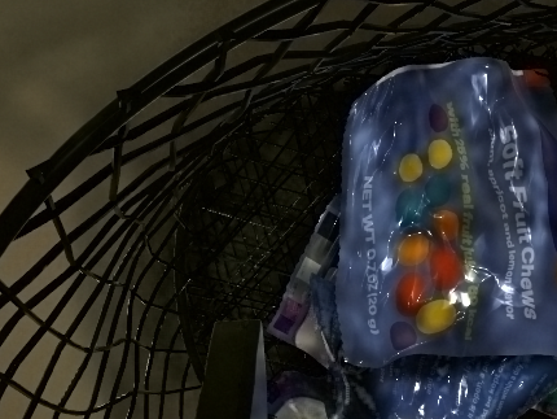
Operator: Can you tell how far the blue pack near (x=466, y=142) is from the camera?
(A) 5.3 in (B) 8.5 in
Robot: (B)
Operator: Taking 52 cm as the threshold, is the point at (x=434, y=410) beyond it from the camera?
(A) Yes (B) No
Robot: (B)
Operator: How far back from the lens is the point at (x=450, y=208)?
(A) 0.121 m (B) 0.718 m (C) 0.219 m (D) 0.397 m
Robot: (C)
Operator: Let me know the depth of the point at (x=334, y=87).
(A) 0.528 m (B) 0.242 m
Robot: (B)
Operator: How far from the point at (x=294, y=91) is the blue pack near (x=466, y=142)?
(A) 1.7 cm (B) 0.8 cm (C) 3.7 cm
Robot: (C)
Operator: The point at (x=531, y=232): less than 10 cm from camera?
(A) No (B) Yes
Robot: (A)
